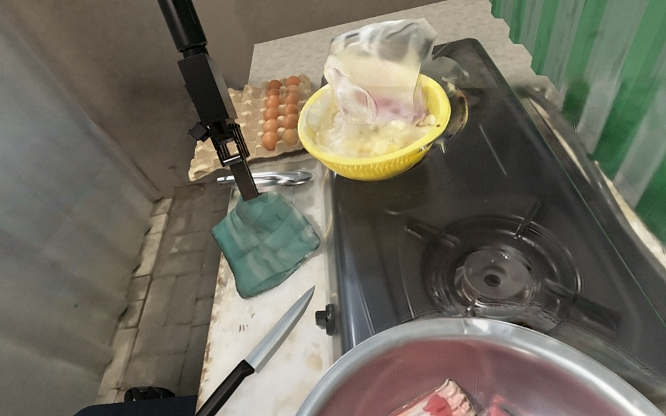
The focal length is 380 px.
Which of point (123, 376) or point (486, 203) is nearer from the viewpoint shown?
point (486, 203)

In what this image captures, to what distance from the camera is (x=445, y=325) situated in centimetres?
34.7

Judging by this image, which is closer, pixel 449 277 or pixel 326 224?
pixel 449 277

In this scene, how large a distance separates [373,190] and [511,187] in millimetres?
192

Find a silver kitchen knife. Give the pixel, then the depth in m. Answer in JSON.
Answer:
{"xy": [281, 331], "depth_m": 0.583}

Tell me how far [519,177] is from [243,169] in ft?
1.338

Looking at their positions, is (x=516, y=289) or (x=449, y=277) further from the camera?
(x=449, y=277)

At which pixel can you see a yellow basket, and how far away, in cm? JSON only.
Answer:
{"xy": [309, 114], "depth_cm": 58.6}

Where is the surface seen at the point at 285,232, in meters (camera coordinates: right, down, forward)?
(-0.082, 0.042, 0.651)

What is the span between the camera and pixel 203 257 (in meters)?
1.539

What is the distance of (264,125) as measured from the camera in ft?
2.835

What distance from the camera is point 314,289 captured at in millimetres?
622

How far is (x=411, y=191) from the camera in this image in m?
0.558

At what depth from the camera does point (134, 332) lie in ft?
4.524

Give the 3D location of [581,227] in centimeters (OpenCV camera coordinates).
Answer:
(30.4, 2.4, 46.3)

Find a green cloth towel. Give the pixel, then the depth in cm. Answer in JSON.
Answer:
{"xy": [278, 242], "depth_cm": 64.8}

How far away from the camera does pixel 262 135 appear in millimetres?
852

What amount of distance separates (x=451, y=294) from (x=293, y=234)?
28.7 centimetres

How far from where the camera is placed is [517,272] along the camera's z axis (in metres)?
0.451

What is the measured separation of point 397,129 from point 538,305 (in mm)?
284
